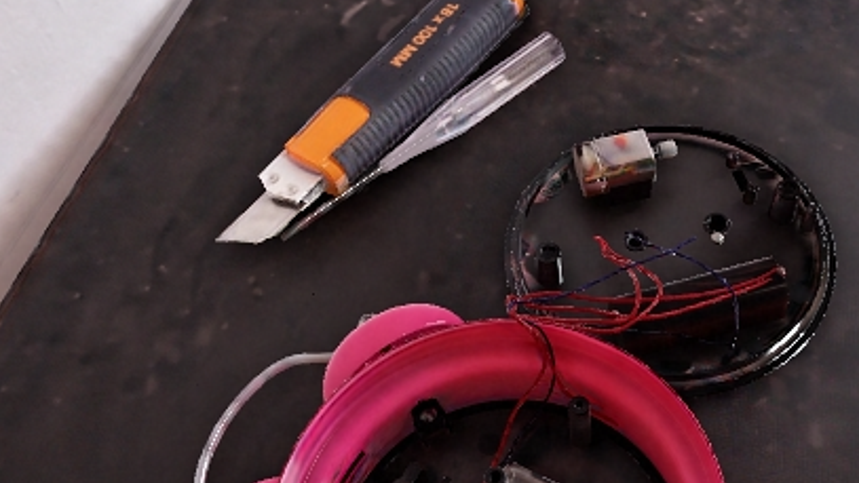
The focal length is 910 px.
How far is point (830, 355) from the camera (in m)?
0.309
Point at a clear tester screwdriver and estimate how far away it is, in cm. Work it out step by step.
Location: (526, 68)
Endpoints: (281, 238), (561, 42)
Apparent span = √((561 - 281)² + (238 - 42)²) = 342 px
True span ≈ 14.0 cm
Depth = focal length × true span / apparent span = 910 × 14.0 / 342 = 37.3 cm
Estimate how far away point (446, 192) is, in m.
0.357
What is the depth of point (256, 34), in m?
0.411
